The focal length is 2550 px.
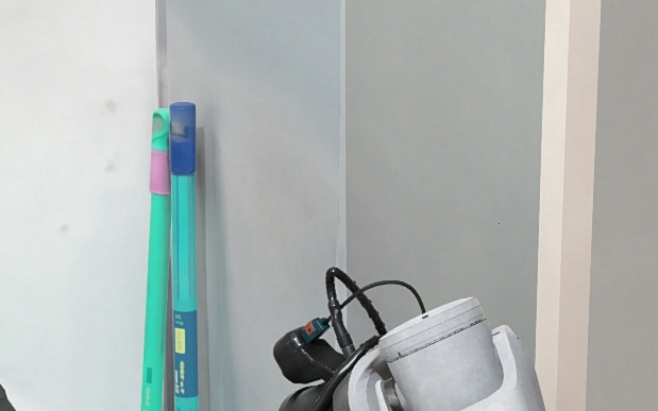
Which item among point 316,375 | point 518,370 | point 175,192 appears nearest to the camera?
point 518,370

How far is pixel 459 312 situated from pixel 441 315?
0.01 metres

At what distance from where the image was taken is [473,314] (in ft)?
5.84

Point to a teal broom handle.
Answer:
(186, 226)

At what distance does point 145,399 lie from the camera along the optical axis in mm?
2574

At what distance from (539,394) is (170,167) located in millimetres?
785

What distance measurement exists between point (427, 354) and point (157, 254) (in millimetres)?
798

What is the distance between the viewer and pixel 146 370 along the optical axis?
2.56 m

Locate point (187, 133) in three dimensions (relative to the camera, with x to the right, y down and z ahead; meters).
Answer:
(-0.136, -0.070, 2.459)

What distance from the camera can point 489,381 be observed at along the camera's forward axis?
69.69 inches

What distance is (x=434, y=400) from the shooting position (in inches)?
69.65

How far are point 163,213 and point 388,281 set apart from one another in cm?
68.4

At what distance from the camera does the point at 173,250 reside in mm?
2493

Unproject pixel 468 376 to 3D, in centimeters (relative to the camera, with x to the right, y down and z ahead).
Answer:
(9.6, 11.8, 176.5)

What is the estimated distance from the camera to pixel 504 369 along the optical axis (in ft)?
5.77

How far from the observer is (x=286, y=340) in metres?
1.90

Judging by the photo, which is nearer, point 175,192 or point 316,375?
point 316,375

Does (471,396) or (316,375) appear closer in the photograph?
(471,396)
